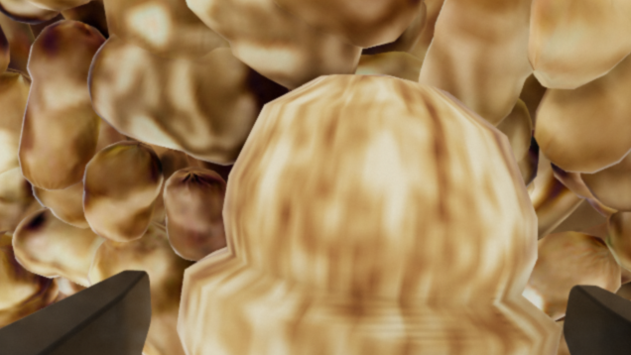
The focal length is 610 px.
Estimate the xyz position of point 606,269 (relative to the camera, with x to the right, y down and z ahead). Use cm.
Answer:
(7.3, 2.3, 15.1)

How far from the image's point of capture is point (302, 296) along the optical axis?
0.082m

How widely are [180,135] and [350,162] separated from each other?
0.206 feet

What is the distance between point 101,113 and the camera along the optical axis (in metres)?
0.136

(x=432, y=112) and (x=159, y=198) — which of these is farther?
(x=159, y=198)

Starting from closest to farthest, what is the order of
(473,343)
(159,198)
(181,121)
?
(473,343) → (181,121) → (159,198)

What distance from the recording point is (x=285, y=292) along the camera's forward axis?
0.083 m

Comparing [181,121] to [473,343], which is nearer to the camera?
[473,343]

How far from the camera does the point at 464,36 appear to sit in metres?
0.103

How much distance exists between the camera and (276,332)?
0.258ft

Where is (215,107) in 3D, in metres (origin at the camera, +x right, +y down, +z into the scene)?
(-0.021, -0.015, 0.129)

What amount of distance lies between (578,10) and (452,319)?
4.5cm

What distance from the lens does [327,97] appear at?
3.57 inches

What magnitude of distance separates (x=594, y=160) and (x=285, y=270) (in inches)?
2.03

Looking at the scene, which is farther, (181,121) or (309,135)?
(181,121)

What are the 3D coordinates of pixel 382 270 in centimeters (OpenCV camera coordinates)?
(0.9, 1.2, 8.0)

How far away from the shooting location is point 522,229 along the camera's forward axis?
3.56 inches

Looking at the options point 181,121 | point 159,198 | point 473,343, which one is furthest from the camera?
point 159,198

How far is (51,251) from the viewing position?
0.167 meters

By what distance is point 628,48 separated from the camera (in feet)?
0.277

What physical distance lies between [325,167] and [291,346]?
24 mm

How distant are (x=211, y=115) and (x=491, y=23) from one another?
2.39 inches

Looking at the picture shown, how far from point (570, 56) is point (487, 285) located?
0.034 m
